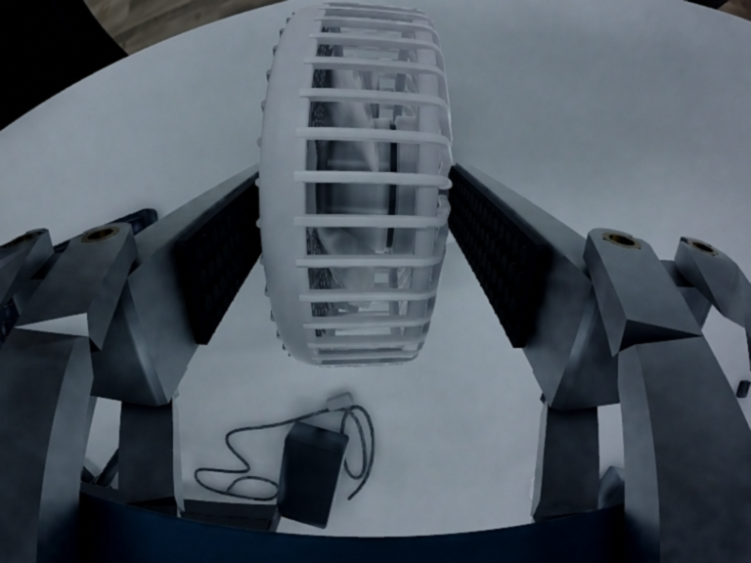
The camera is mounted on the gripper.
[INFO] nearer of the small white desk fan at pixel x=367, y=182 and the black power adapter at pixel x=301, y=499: the small white desk fan
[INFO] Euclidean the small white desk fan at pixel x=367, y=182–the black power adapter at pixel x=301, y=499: 32 cm
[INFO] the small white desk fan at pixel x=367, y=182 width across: 4 cm
